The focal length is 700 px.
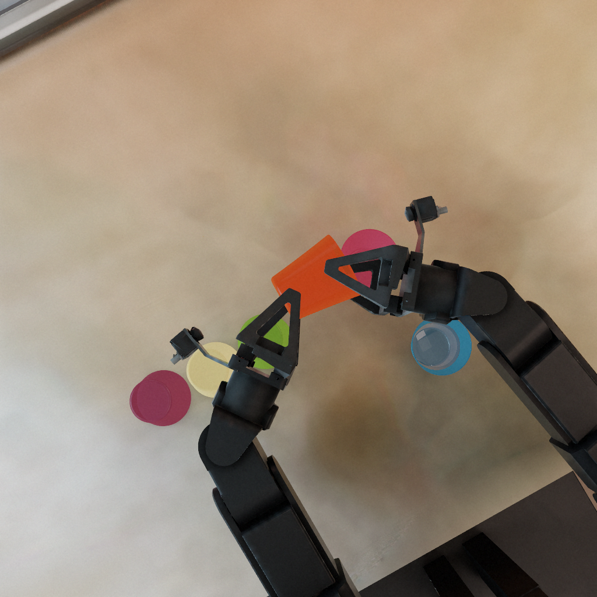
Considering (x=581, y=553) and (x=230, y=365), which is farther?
(x=581, y=553)

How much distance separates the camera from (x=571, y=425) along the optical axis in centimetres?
76.9

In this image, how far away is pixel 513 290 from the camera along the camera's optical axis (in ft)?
2.512

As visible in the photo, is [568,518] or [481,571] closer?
[481,571]

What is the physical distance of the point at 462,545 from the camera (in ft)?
4.755

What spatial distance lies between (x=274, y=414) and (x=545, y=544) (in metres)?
0.951

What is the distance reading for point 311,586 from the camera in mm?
753

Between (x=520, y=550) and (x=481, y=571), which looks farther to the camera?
(x=520, y=550)

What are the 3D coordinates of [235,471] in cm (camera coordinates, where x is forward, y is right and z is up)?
(74.2, -6.7, -18.5)

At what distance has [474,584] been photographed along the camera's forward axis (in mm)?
1442

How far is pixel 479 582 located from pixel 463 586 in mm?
222

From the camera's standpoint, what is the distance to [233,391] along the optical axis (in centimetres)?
75.7

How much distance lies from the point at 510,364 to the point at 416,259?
16.0 cm

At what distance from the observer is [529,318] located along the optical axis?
2.503ft

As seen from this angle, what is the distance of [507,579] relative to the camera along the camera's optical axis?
118.2cm

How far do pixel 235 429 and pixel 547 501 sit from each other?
0.972m

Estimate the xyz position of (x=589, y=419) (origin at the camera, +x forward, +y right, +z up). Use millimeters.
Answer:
(771, 323, -134)

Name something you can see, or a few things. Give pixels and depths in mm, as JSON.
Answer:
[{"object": "purple cup", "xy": [165, 406], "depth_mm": 906}]
